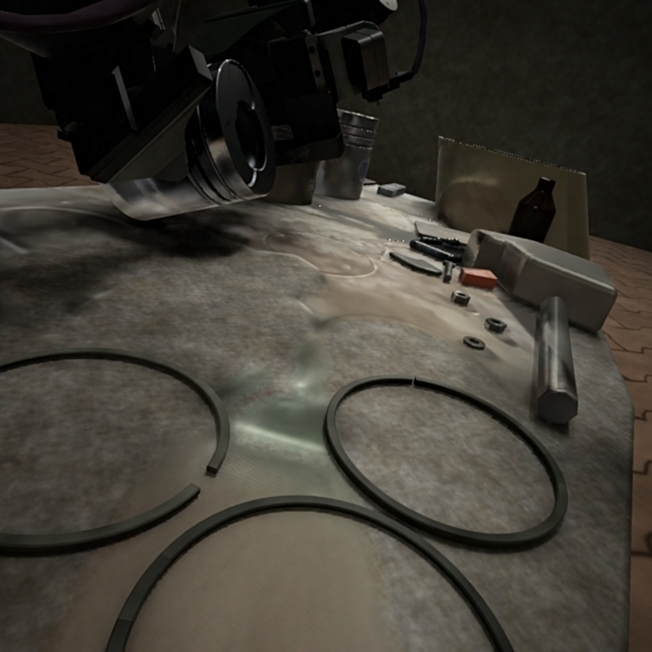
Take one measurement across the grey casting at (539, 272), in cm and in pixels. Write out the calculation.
Physical size: about 16.2 cm
Edges: (468, 241), (613, 305)
Apparent size = sqrt((613 - 468)^2 + (305 - 241)^2) = 158 px
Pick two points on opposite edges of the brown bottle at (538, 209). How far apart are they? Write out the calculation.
Physical size: about 4.8 cm
Edges: (518, 202), (554, 216)
Apparent size = sqrt((554 - 518)^2 + (216 - 202)^2) = 39 px
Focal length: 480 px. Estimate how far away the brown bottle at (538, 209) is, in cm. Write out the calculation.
Depth = focal length * physical size / apparent size = 480 * 4.8 / 39 = 59.1 cm
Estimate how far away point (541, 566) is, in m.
0.17
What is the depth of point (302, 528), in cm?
16.7
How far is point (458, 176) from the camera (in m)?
0.75
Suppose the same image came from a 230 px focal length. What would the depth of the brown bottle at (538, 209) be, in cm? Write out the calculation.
Depth = focal length * physical size / apparent size = 230 * 4.8 / 39 = 28.3 cm
